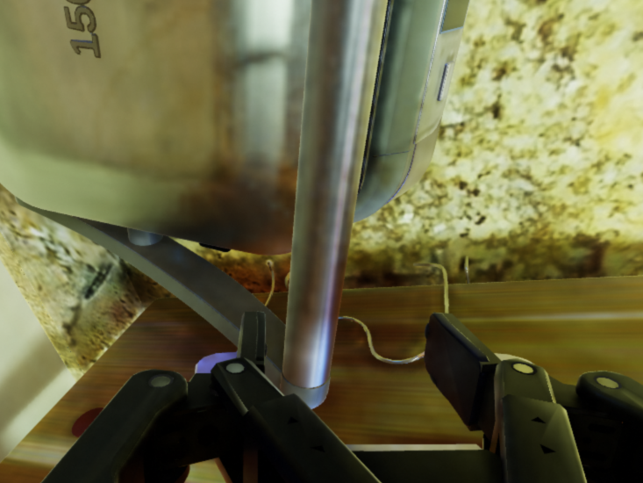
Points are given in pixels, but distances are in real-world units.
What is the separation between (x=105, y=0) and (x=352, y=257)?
0.856 ft

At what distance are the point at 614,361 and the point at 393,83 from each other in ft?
0.608

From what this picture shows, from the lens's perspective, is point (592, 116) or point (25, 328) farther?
point (25, 328)

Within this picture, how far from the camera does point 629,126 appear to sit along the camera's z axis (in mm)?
305

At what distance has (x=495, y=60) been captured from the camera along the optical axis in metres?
0.305

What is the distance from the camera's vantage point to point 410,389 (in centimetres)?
27.2

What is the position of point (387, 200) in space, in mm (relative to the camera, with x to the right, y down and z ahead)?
(38, -24, 288)

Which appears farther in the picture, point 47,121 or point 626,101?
point 626,101

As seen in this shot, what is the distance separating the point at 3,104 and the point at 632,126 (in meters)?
0.348

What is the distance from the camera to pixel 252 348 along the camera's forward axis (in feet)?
0.427

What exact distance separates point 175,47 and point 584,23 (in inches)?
9.04

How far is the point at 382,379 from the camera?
0.930 feet

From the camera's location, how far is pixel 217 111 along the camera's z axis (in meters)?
0.201

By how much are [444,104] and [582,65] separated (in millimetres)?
79

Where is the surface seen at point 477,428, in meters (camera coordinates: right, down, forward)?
(0.043, 0.053, 0.135)

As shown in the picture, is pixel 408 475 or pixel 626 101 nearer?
pixel 408 475

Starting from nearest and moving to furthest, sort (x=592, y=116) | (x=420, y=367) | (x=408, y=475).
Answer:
(x=408, y=475), (x=420, y=367), (x=592, y=116)

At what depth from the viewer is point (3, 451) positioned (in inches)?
13.54

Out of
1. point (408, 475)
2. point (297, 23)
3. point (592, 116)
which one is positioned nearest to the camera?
point (408, 475)

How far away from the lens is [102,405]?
315mm

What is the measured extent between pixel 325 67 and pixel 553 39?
21.9cm

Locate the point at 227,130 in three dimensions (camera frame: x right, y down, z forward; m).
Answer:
(-0.041, -0.048, 0.205)

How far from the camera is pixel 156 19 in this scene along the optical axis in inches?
7.34
